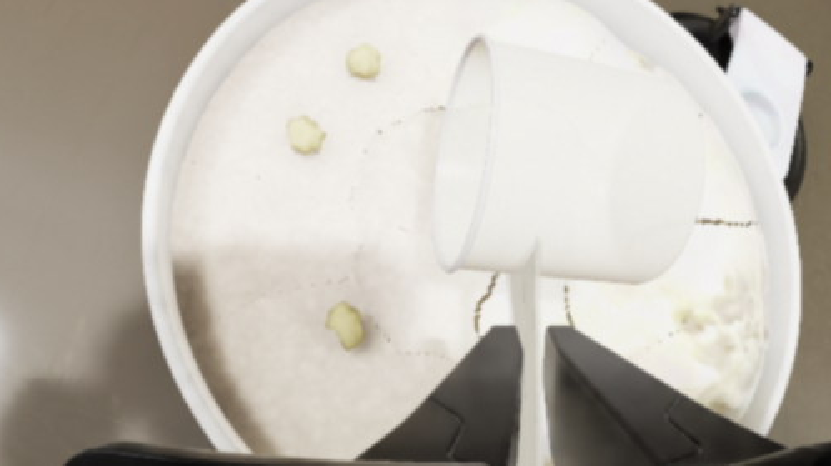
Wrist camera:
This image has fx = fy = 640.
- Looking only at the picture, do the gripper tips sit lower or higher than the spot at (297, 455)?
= Higher
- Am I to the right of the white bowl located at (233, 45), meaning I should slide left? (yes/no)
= Yes
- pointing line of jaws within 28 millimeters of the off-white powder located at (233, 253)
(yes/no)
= No
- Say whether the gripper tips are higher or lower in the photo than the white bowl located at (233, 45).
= Lower
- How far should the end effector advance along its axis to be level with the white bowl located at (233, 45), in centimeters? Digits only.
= 5.1
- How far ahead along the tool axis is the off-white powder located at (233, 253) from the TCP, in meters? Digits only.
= 0.029
